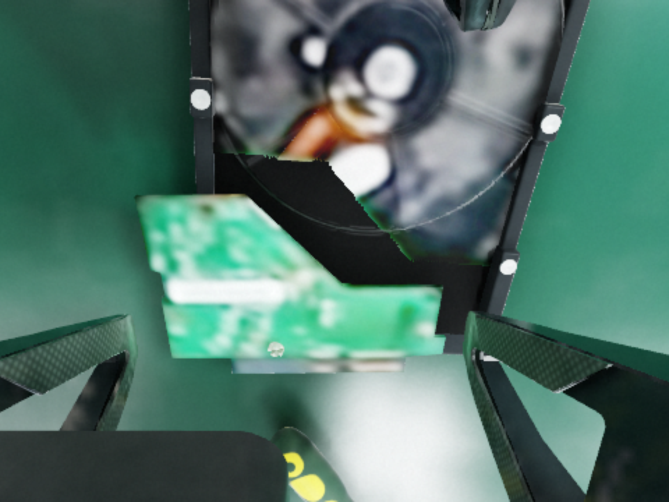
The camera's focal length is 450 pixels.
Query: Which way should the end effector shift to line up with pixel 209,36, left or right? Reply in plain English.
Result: It's left for pixel 209,36.
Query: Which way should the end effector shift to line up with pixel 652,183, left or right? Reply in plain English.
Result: It's right for pixel 652,183.
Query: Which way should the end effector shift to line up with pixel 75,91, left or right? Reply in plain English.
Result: It's left for pixel 75,91.
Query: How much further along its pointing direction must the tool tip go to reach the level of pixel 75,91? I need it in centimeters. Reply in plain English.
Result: Approximately 3.9 centimetres.
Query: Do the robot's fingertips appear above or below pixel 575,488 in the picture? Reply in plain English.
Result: In the picture, the robot's fingertips are above pixel 575,488.
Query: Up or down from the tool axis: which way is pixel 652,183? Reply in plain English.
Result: Go up.
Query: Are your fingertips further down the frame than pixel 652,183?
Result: Yes.
